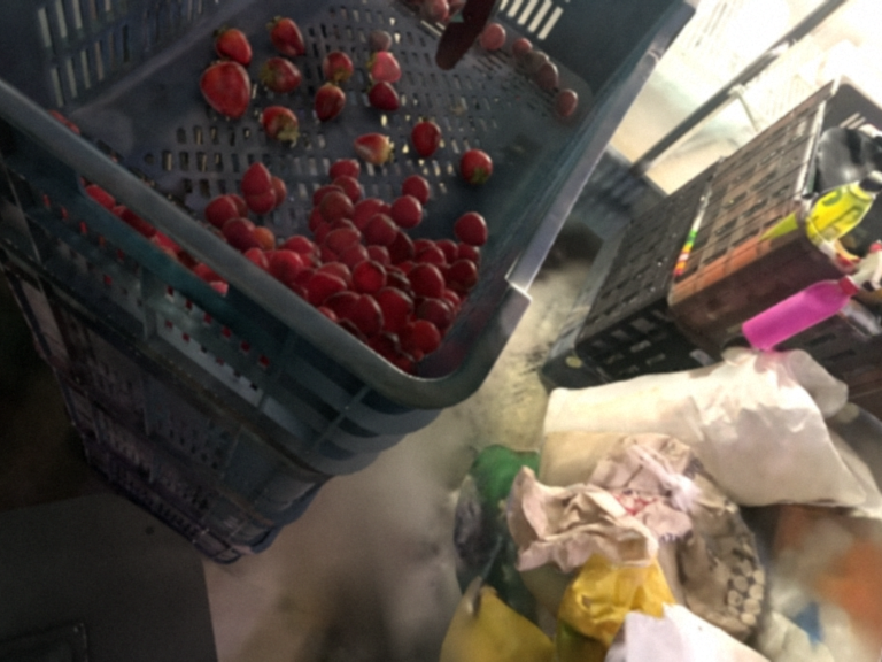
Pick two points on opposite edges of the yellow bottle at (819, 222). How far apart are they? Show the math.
Real span ≈ 7.7 cm
Edge pixels: (805, 203), (833, 241)
Span in the image = √((833 - 805)² + (241 - 203)²) = 47 px
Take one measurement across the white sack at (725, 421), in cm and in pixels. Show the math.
Real span ≈ 25.4 cm
Edge pixels: (712, 475), (747, 341)
Span in the image = √((747 - 712)² + (475 - 341)²) = 138 px
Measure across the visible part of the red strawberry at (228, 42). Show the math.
Real span ≈ 4.4 cm
Edge pixels: (216, 30), (250, 64)
Span in the image = √((250 - 216)² + (64 - 30)²) = 48 px
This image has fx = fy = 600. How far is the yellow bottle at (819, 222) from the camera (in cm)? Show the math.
Depth = focal length · real span / span in the image = 600 · 7.7 / 47 = 98.3 cm
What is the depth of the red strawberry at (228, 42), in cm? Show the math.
Depth = focal length · real span / span in the image = 600 · 4.4 / 48 = 55.0 cm
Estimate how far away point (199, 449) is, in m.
0.636
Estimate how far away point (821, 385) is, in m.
1.051
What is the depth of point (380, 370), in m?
0.297
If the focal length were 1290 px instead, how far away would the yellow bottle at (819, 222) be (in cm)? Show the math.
Depth = focal length · real span / span in the image = 1290 · 7.7 / 47 = 211.3 cm
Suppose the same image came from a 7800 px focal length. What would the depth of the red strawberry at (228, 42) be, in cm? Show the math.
Depth = focal length · real span / span in the image = 7800 · 4.4 / 48 = 715.0 cm
